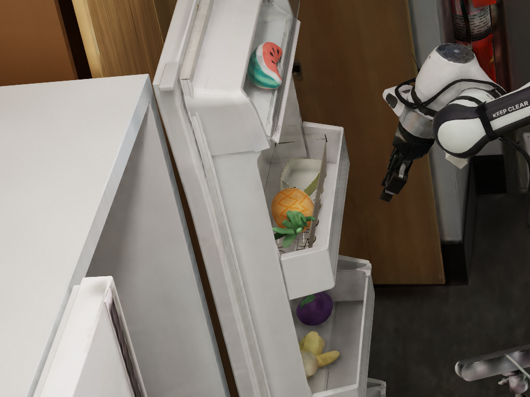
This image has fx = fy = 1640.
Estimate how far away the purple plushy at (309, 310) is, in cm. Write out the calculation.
Real size: about 7.7 cm
Endpoints: (296, 314), (332, 304)
Apparent size = sqrt((332 - 296)^2 + (314 - 304)^2) = 37 px
Depth = focal length * real size / apparent size = 1640 * 7.7 / 37 = 341.3 cm
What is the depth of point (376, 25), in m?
4.160
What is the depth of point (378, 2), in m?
4.118
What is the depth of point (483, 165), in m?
5.038
